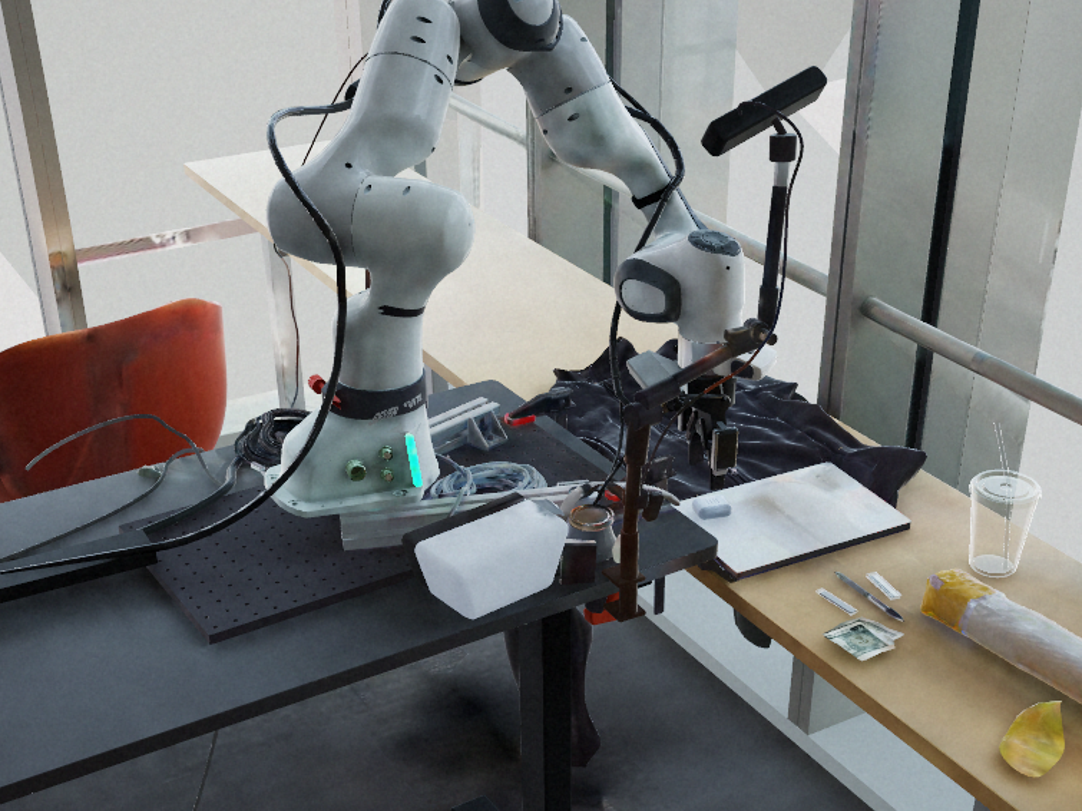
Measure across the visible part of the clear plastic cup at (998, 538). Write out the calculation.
True size ≈ 7.2 cm
Edges: (970, 534), (1024, 543)
Size in the image = sqrt((1024 - 970)^2 + (543 - 534)^2) = 55 px
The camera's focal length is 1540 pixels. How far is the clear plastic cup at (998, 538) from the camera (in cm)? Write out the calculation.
Depth = focal length * true size / size in the image = 1540 * 7.2 / 55 = 201.6 cm
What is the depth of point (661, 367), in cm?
207.8
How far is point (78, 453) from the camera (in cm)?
284.8
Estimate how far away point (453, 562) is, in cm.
178.3
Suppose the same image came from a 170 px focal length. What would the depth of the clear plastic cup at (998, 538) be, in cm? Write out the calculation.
Depth = focal length * true size / size in the image = 170 * 7.2 / 55 = 22.3 cm
